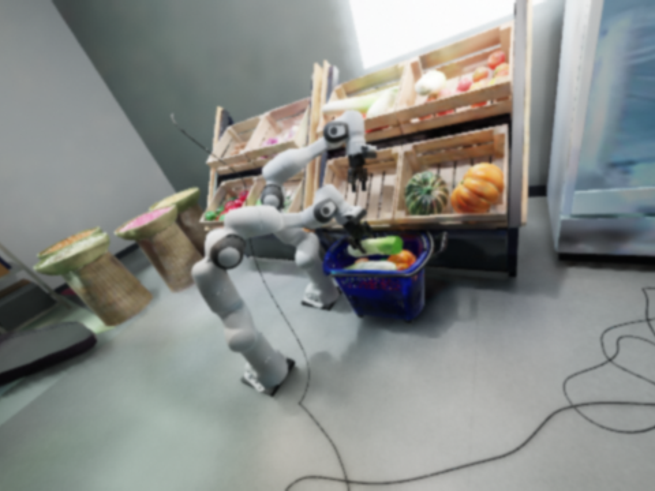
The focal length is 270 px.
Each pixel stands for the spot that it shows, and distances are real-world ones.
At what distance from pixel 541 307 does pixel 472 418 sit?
56.7 centimetres

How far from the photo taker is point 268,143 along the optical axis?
5.323 feet

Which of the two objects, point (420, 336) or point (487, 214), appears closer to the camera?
point (487, 214)

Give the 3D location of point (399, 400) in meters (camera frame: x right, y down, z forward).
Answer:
(0.270, 0.565, 0.959)

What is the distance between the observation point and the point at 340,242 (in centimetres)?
134.7

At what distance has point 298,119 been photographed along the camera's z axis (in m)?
1.775

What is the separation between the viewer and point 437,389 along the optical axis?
0.944 m

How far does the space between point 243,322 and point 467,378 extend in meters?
0.842

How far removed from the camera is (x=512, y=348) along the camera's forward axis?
0.971 m

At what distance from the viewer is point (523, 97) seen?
956 millimetres

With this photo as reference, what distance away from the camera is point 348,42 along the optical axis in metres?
1.790

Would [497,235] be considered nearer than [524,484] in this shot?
No

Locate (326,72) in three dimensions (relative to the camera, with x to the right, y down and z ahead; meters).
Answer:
(0.009, -1.002, 1.540)

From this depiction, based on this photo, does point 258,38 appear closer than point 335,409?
No

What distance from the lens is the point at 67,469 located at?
1.197 m

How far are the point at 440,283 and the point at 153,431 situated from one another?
59.19 inches

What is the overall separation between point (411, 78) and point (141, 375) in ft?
7.034
